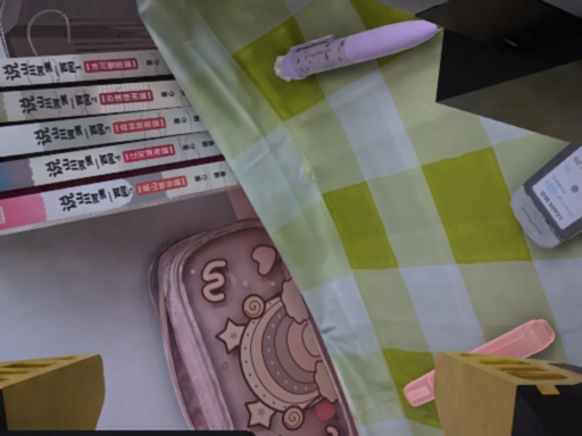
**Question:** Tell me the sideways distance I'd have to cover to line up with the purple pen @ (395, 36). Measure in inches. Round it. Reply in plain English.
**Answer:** Best guess: 2 in right.

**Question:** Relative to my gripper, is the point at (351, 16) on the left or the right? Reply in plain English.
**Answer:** Right, as far as I can tell.

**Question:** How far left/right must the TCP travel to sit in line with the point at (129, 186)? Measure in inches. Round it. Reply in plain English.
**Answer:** Probably 3 in left.

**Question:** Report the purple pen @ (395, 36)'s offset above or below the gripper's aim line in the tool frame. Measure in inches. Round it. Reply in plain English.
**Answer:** You need 4 in up.

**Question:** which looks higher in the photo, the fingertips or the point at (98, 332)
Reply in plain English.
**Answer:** In the photo, the point at (98, 332) appears higher than the fingertips.

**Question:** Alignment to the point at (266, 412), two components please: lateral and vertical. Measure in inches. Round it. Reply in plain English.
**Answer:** That's 0 in left and 7 in down.

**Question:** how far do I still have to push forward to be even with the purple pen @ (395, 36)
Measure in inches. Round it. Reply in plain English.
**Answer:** Roughly 6 in.

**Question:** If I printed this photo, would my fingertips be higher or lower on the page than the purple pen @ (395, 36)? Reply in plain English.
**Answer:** The fingertips are lower in the photo.

